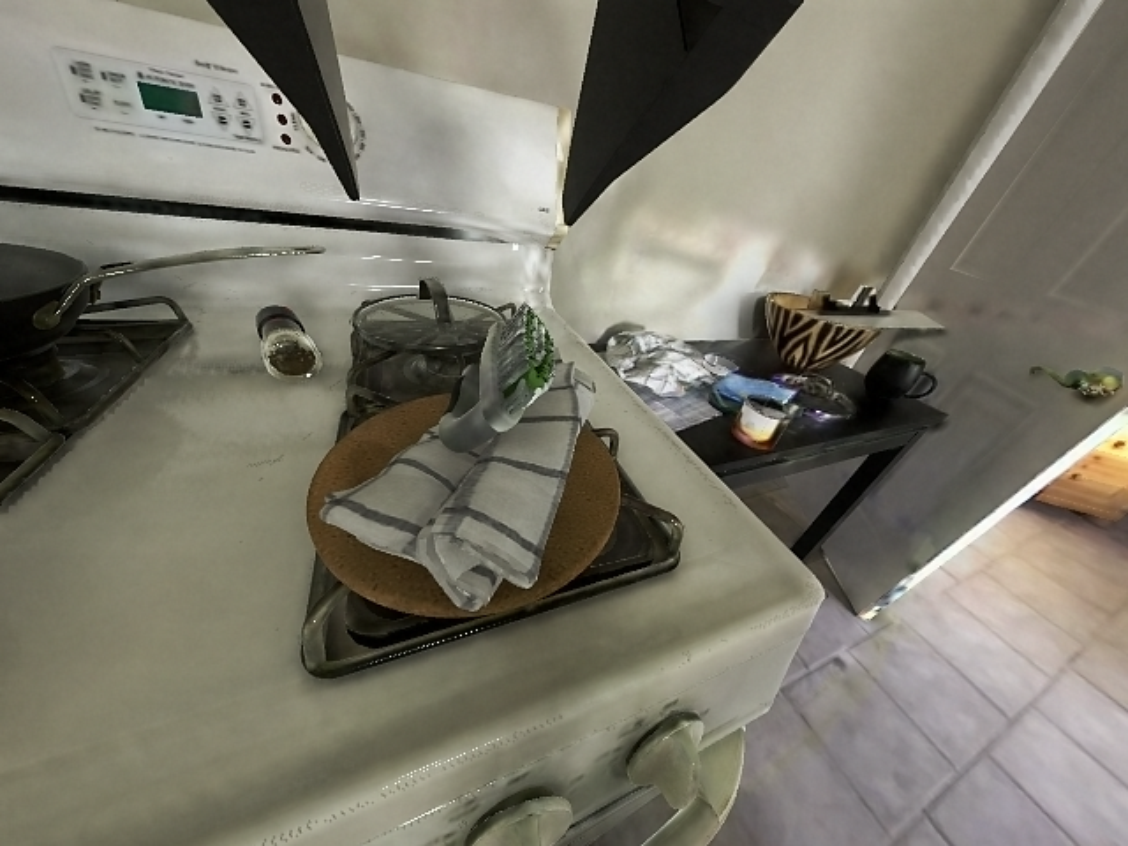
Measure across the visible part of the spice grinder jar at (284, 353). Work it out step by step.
Real size ~ 4.9 cm
Endpoints: (266, 369), (308, 335)
Apparent size = sqrt((308 - 266)**2 + (369 - 335)**2) = 54 px
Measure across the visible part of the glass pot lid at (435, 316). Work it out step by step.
Real size ~ 16.8 cm
Endpoints: (351, 316), (505, 316)
Apparent size = 505 - 351 = 154 px
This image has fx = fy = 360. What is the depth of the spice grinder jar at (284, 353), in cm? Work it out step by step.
Depth = focal length * real size / apparent size = 360 * 4.9 / 54 = 32.7 cm
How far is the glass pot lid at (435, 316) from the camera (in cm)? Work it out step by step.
Depth = focal length * real size / apparent size = 360 * 16.8 / 154 = 39.3 cm
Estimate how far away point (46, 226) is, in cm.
38.6
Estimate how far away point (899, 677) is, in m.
1.087
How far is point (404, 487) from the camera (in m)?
0.156
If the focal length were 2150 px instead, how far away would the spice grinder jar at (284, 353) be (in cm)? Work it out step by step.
Depth = focal length * real size / apparent size = 2150 * 4.9 / 54 = 195.1 cm
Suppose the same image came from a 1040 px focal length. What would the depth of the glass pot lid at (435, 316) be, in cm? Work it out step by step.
Depth = focal length * real size / apparent size = 1040 * 16.8 / 154 = 113.5 cm
